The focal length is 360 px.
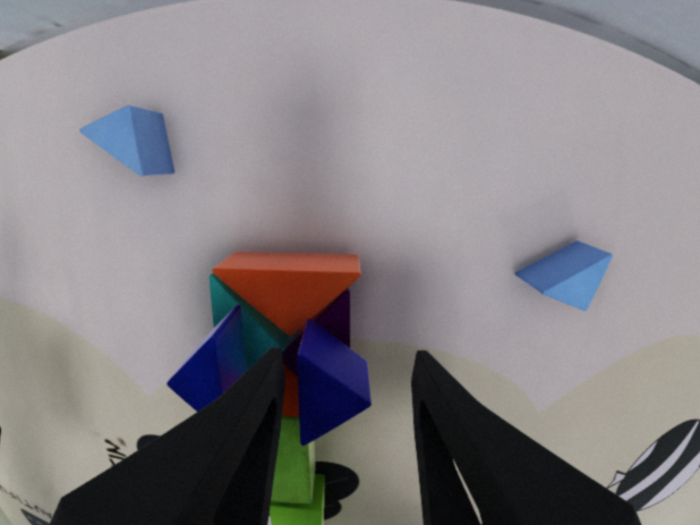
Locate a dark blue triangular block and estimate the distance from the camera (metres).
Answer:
[330, 370], 0.106 metres

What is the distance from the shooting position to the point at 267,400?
0.084 metres

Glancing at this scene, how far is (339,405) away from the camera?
106 millimetres

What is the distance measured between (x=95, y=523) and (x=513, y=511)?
0.185ft

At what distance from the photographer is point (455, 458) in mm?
63

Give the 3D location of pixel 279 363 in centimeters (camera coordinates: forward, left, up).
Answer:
(9.9, 2.0, -2.9)

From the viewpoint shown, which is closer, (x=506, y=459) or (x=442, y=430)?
(x=506, y=459)

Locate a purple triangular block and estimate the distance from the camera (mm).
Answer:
[339, 323], 129 mm

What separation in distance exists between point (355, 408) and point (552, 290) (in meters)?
0.087

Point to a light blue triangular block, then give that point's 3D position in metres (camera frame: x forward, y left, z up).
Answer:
(141, 144), at (0.115, 0.078, 0.044)

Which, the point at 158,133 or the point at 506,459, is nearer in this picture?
the point at 506,459

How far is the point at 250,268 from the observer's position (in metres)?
0.126

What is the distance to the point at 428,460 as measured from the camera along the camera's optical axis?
8.5 centimetres

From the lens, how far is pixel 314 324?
0.411 ft

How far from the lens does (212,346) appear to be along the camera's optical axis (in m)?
0.099

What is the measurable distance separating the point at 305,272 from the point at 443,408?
6.8 centimetres

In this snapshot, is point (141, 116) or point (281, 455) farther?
point (281, 455)

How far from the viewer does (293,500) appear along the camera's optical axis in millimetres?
154

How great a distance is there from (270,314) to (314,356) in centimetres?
3.0

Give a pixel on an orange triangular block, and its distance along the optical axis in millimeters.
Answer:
[255,278], 124 millimeters

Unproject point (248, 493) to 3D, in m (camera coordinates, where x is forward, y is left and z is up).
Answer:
(0.078, 0.026, -0.059)
